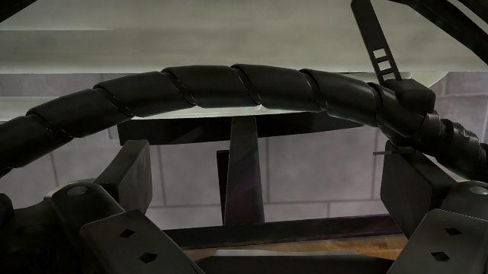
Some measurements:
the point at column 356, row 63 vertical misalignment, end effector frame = 0.014 m up
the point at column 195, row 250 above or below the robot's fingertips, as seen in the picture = below
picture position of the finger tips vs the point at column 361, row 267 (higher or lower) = higher
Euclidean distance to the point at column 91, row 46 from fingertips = 0.144 m
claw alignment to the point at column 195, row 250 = 0.067 m left and 0.253 m down
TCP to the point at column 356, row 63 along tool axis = 0.103 m
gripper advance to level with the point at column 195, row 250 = 0.319 m
